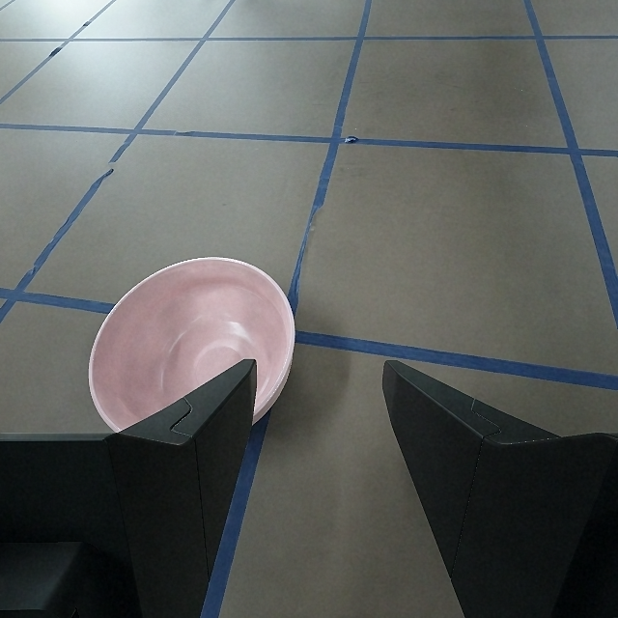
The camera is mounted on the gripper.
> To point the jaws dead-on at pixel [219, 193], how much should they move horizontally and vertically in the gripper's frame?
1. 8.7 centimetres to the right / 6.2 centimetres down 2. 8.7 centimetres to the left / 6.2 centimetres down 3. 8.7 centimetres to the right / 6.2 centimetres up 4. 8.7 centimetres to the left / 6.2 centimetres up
4
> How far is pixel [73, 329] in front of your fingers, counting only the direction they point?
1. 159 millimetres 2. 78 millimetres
1
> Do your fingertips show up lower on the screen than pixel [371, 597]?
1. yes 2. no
2
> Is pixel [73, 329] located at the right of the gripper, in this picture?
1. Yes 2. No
2
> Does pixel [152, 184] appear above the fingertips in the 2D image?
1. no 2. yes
2
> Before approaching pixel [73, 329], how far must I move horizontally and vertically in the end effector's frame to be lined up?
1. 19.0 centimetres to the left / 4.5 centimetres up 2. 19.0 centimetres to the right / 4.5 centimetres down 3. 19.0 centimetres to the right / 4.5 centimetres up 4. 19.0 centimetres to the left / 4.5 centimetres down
4
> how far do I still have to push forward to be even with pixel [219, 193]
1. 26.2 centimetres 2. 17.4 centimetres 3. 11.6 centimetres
1
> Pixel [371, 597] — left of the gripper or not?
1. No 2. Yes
1
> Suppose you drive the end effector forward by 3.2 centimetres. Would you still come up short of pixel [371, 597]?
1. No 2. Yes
1
